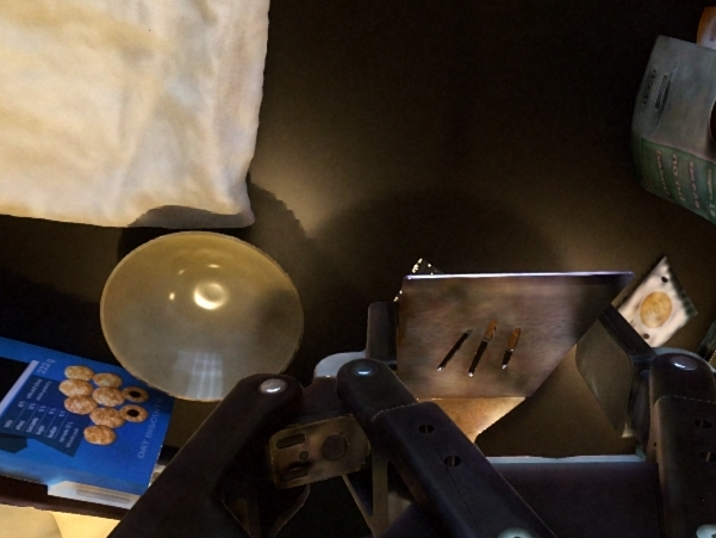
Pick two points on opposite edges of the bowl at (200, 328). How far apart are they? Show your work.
Physical size ≈ 16.4 cm
Edges: (112, 352), (288, 275)
Size in the image = √((288 - 112)² + (352 - 275)²) = 192 px
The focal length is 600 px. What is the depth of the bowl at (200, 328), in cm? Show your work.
Depth = focal length · physical size / size in the image = 600 · 16.4 / 192 = 51.2 cm
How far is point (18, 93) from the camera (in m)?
0.45
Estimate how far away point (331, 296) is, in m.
0.58
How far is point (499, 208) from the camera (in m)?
0.56
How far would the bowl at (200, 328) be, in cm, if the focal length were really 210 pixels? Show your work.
Depth = focal length · physical size / size in the image = 210 · 16.4 / 192 = 17.9 cm
